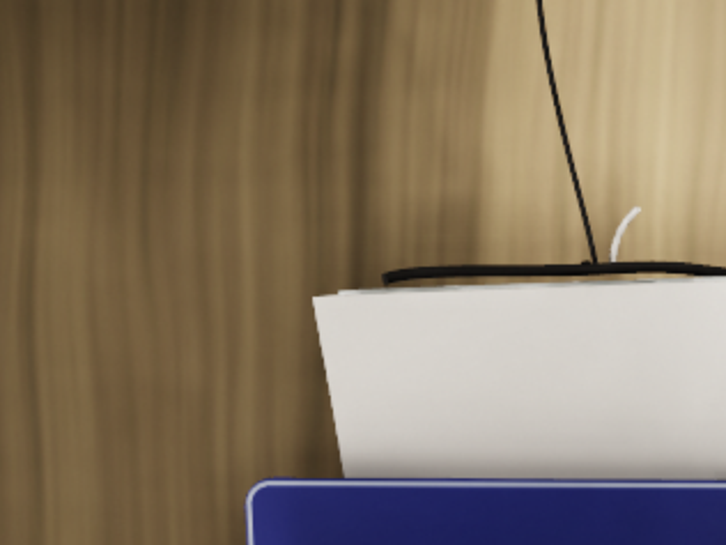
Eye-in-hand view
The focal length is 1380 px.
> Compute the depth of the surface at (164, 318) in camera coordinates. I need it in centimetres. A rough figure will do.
17 centimetres or so.
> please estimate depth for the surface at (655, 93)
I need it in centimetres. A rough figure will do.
Close to 16 centimetres.
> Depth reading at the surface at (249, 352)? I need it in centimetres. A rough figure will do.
17 centimetres or so.
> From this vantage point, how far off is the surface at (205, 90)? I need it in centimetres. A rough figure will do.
The camera is 17 centimetres from the surface at (205, 90).
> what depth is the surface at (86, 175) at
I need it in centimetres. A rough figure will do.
Estimated at 17 centimetres.
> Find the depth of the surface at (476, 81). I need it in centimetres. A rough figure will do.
Its depth is about 16 centimetres.
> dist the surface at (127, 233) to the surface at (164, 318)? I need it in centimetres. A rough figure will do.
Somewhere around 1 centimetre.
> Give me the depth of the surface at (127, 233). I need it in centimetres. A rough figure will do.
17 centimetres or so.
